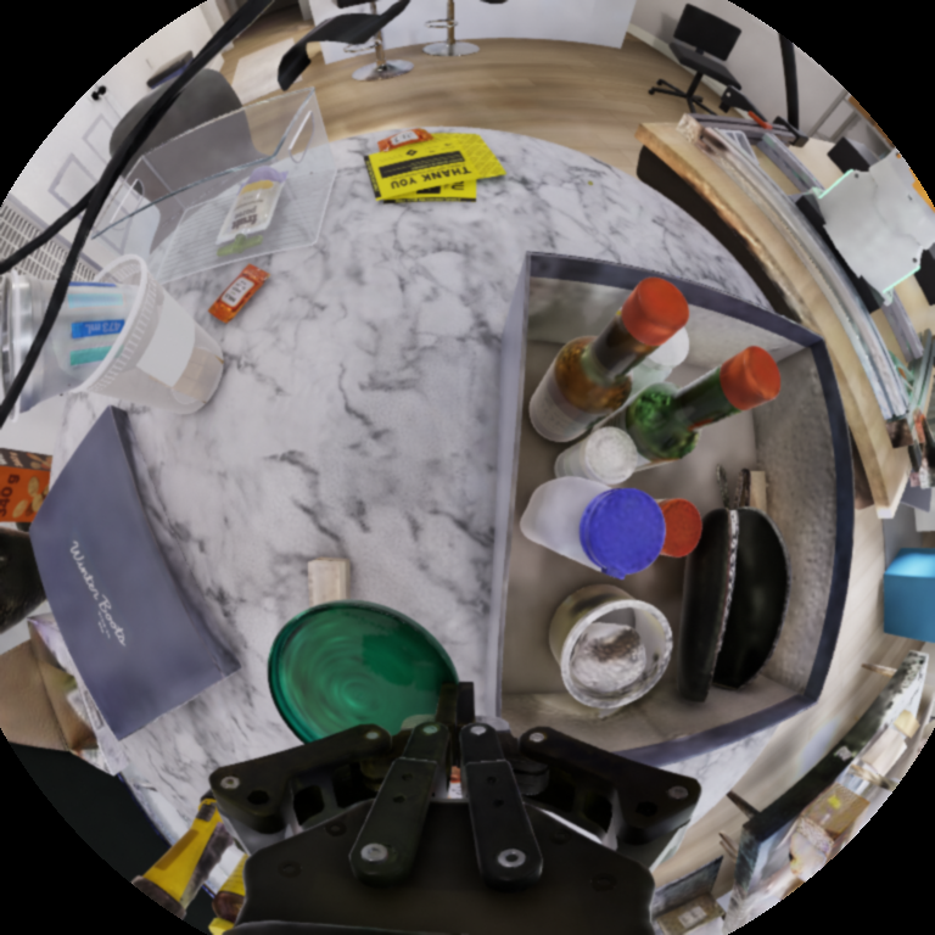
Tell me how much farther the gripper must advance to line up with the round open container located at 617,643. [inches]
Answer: Around 3.6 inches to go.
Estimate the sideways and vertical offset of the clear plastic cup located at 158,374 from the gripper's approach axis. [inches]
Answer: Move 9.3 inches left and 7.1 inches up.
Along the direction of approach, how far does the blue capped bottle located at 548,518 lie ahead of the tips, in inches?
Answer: That'd be 1.5 inches.
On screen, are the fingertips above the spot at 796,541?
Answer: No.
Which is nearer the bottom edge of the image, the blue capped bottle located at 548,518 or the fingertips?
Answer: The fingertips are nearer the bottom of the image than the blue capped bottle located at 548,518.
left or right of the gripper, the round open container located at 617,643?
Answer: I'd say right.
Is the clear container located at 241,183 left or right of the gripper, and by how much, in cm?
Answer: Probably 19.0 centimetres left.
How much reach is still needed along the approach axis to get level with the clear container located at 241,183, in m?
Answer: Approx. 0.030 metres.
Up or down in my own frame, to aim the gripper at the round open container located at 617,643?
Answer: Shift down.
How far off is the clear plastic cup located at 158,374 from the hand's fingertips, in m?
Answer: My estimate: 0.302 metres.
